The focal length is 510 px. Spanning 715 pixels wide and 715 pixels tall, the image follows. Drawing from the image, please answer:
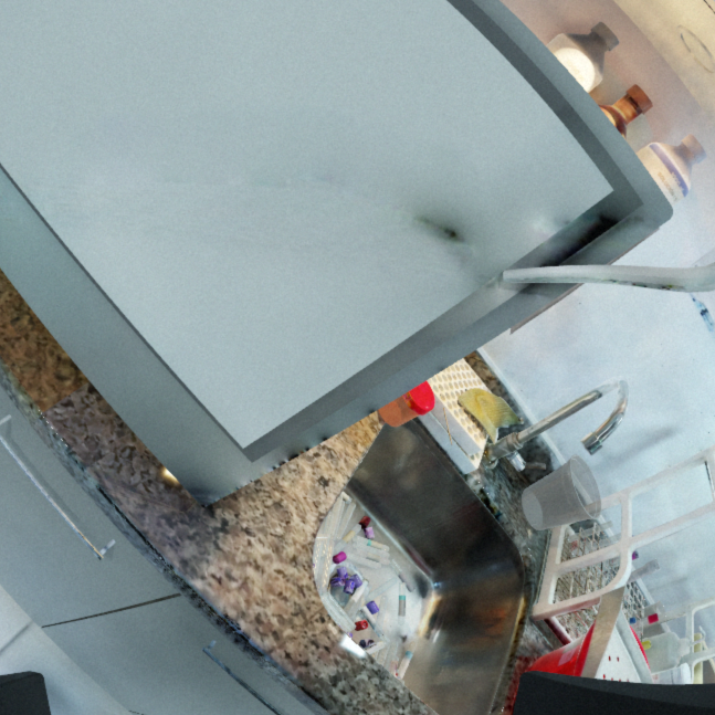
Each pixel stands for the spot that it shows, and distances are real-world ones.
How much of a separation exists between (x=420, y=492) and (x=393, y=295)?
641 millimetres

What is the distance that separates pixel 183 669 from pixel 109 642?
193 millimetres

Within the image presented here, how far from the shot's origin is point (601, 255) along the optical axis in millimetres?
216

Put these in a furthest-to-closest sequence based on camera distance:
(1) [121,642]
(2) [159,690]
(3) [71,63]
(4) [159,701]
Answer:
(4) [159,701] > (2) [159,690] > (1) [121,642] > (3) [71,63]

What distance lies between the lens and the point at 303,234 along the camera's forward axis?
26.2 cm

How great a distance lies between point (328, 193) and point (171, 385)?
0.196 metres

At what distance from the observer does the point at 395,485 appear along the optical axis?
2.808 ft

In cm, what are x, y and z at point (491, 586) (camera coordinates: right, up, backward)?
(24.6, -39.8, -83.0)

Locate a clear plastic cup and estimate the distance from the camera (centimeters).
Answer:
[560, 503], 79.2 centimeters

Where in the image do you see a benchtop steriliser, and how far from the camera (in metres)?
(326, 114), 0.226 metres

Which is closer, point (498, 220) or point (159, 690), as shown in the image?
point (498, 220)

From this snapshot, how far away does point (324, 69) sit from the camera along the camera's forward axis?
0.705 ft

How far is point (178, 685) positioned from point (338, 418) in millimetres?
583

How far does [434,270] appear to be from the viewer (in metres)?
0.247

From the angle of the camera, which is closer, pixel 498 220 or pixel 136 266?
pixel 498 220

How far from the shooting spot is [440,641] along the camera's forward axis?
31.08 inches

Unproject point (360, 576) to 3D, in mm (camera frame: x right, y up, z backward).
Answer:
(13, -365, -810)

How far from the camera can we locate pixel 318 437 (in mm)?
330

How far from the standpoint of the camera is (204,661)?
1.670 ft
